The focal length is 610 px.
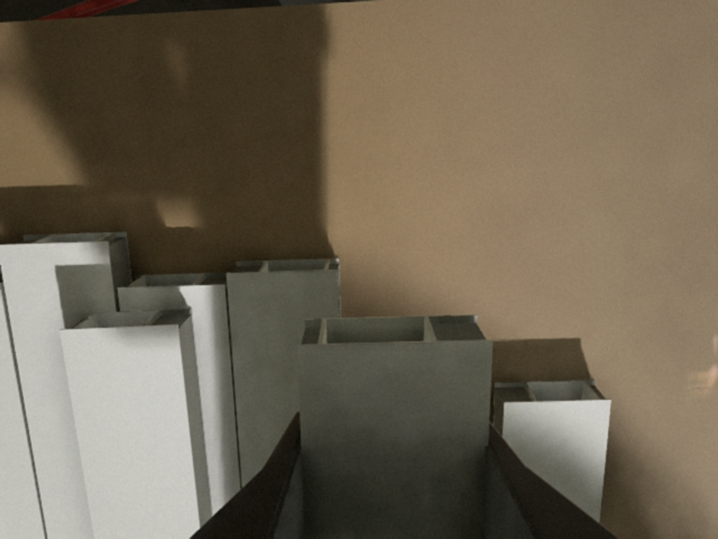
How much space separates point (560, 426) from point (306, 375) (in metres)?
0.150

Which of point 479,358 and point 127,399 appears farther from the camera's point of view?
point 127,399

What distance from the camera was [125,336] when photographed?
217mm

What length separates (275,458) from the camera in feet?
0.430

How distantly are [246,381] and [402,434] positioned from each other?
11.8cm

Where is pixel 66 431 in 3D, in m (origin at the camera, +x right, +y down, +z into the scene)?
(-0.119, 0.066, 0.248)

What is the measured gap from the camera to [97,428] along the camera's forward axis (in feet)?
0.743

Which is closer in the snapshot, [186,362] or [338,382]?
[338,382]

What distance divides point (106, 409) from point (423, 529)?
5.37 inches

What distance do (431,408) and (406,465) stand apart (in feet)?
0.050

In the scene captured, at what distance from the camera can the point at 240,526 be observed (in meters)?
0.108

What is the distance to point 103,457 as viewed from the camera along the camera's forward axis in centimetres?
22.9

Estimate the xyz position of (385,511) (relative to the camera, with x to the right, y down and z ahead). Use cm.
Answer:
(0.6, 5.6, 14.1)

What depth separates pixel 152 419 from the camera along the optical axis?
0.738 ft

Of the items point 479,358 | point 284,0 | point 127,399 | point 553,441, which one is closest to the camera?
point 479,358

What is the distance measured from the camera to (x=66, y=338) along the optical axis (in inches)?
8.56

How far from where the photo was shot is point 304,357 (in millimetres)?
132

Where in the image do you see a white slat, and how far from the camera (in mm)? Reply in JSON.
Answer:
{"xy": [128, 367], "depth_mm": 220}
